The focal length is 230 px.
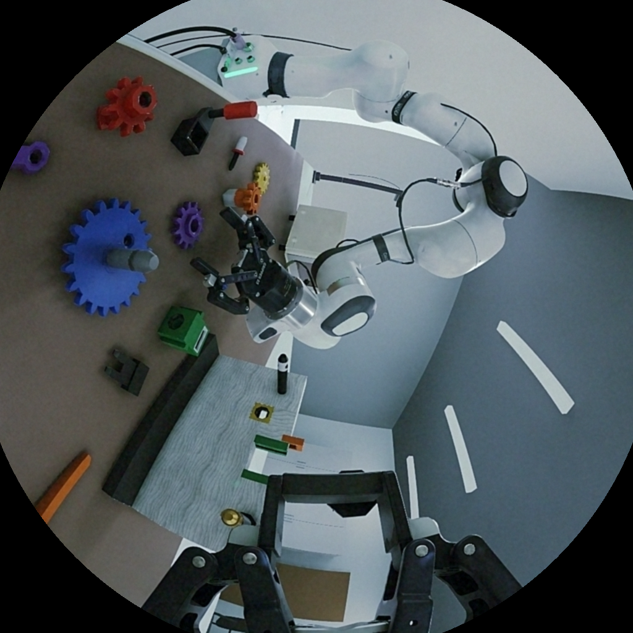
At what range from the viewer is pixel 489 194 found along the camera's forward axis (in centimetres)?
29.6

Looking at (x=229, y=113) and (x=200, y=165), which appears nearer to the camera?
(x=229, y=113)

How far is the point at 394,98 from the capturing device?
1.051ft

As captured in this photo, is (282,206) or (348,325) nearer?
(348,325)

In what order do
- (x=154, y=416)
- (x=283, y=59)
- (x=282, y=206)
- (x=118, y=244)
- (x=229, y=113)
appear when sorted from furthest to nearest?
(x=282, y=206), (x=283, y=59), (x=154, y=416), (x=229, y=113), (x=118, y=244)

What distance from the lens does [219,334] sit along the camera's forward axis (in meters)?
0.459

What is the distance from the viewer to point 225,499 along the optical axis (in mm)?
218

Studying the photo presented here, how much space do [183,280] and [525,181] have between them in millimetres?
603

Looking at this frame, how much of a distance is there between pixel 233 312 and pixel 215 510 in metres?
0.272

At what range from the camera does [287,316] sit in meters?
0.377

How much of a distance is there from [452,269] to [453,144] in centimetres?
26.7

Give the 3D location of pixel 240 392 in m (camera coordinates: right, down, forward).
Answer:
(-0.128, 0.128, 0.365)

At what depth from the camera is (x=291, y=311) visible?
37.4 cm

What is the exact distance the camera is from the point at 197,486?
0.223m

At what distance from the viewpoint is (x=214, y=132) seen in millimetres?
253

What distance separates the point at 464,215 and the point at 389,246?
172 mm

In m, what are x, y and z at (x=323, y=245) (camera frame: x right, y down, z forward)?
(0.023, -0.226, 0.721)
